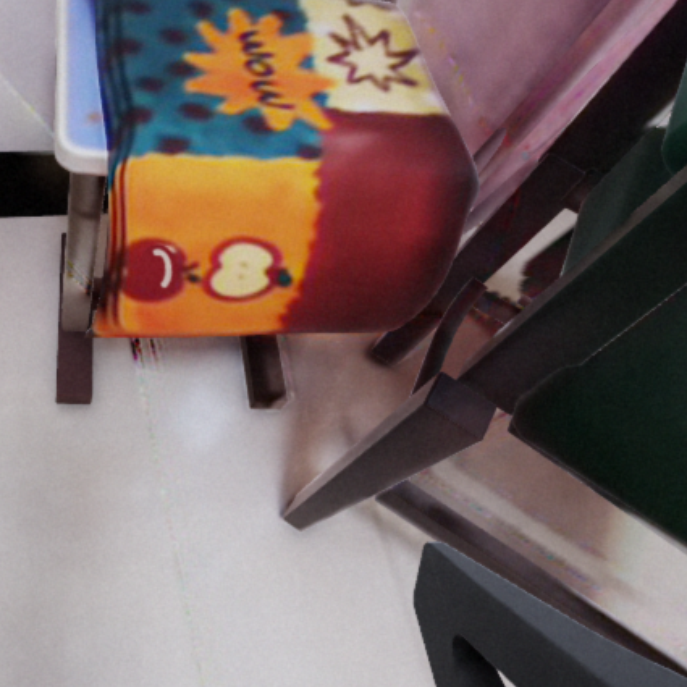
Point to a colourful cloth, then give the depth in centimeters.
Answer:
[330,168], 51.9 centimeters

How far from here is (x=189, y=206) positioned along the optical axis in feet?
1.525

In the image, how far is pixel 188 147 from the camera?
0.468 meters

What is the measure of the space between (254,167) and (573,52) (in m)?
0.414

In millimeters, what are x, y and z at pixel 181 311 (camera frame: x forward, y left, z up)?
(523, 149, 29)

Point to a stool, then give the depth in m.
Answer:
[75, 259], 0.661 m

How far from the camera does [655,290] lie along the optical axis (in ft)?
1.378

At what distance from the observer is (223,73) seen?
52.9 centimetres

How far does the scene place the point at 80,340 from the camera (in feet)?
2.533

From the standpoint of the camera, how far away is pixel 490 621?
0.096 meters

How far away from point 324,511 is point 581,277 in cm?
41.0

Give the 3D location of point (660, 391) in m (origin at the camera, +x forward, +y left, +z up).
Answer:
(0.496, -0.185, -0.031)

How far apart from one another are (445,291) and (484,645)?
795 mm

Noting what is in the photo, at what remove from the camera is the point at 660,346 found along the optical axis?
0.519m

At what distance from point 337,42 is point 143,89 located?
0.690 ft

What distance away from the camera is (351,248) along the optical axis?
555 mm
